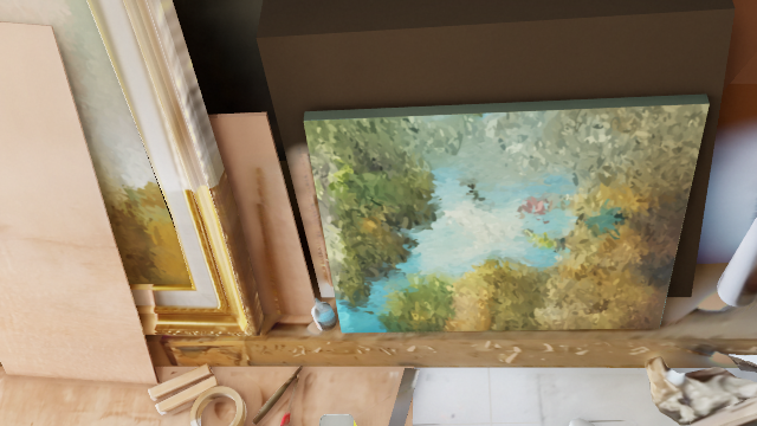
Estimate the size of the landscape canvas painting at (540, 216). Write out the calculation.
Physical size ~ 58.8 cm
Edges: (323, 226), (685, 210)
Apparent size = sqrt((685 - 323)**2 + (226 - 210)**2) = 362 px
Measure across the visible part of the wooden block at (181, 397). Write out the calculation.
Physical size ~ 12.4 cm
Edges: (157, 410), (217, 380)
Apparent size = sqrt((217 - 157)**2 + (410 - 380)**2) = 67 px
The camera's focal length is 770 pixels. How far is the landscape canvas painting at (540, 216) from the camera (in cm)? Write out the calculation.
Depth = focal length * physical size / apparent size = 770 * 58.8 / 362 = 125.1 cm
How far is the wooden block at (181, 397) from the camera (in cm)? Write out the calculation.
Depth = focal length * physical size / apparent size = 770 * 12.4 / 67 = 142.5 cm
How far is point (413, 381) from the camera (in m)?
1.444
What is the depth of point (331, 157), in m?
1.235
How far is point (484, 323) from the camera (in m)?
1.388
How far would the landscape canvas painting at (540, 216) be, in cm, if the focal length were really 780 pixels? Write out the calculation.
Depth = focal length * physical size / apparent size = 780 * 58.8 / 362 = 126.7 cm
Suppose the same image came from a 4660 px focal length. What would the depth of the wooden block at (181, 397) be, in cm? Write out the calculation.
Depth = focal length * physical size / apparent size = 4660 * 12.4 / 67 = 862.4 cm
